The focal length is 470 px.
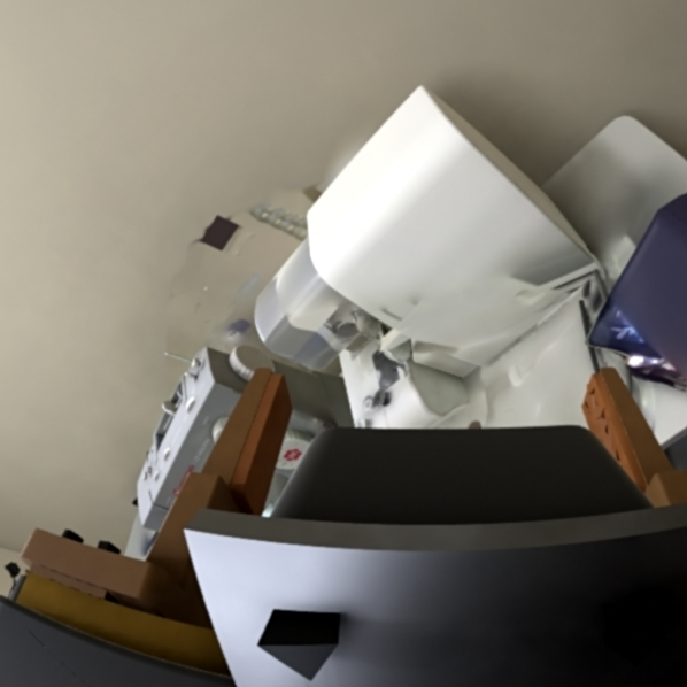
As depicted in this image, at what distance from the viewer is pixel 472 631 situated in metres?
0.019

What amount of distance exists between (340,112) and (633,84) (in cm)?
43.3

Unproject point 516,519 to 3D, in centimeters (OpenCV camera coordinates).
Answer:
(0.9, 0.9, 2.2)

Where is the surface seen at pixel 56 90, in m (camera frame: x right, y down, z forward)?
(-0.367, -0.289, 0.441)

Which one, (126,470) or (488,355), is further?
(126,470)

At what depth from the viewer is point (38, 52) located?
0.398 m

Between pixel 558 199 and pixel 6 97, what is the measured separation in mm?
766

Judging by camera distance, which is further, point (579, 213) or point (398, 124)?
point (579, 213)

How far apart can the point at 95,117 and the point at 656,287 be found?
0.672 meters

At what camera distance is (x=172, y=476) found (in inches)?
27.10

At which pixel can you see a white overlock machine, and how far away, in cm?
[380, 267], 47.2 cm

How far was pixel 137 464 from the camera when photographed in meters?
1.135

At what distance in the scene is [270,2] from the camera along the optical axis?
411 mm

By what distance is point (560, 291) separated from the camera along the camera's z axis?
512 mm

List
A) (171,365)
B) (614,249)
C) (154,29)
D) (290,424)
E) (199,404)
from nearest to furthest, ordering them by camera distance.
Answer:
(154,29) → (614,249) → (199,404) → (290,424) → (171,365)

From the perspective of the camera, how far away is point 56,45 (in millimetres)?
399

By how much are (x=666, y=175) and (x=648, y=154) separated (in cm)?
4.7

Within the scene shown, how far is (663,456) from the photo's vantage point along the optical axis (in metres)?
0.075
